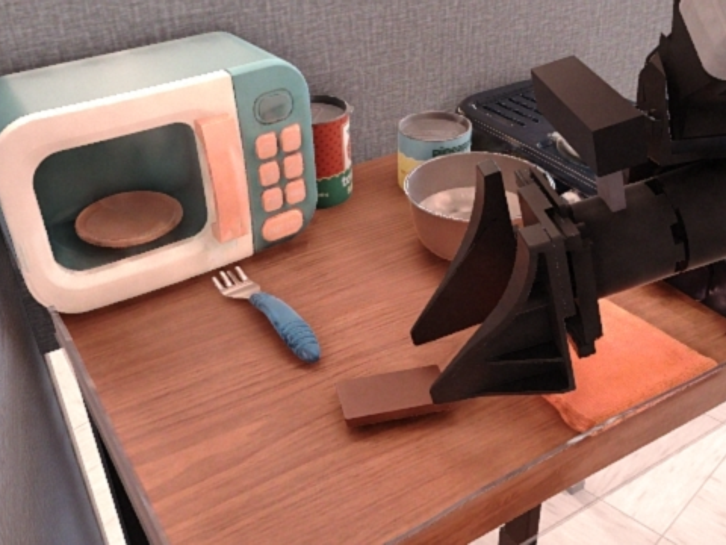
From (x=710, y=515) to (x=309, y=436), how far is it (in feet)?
3.456

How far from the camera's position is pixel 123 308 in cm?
60.7

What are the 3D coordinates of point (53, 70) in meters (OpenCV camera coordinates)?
(-0.223, -0.146, 0.593)

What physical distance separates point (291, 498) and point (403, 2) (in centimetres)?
48.1

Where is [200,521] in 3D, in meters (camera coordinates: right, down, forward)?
(-0.087, 0.133, 0.439)

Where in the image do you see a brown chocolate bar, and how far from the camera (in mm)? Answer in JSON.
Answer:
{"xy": [395, 403], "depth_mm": 490}

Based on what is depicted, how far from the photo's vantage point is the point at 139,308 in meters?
0.606

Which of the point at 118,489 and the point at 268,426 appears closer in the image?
the point at 268,426

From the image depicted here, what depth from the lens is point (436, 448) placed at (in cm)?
47.7

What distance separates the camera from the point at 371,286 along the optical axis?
2.028 feet

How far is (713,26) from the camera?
0.380 meters

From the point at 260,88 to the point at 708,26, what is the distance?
12.50 inches

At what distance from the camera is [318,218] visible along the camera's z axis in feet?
2.322

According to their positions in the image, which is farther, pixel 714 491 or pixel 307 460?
pixel 714 491

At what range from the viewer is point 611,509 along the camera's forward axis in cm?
132.9

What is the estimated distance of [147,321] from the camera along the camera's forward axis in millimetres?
592

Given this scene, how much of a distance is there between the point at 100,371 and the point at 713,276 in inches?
16.64

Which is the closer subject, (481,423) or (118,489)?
(481,423)

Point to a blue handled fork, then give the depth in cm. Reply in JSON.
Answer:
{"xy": [280, 311], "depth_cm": 56.4}
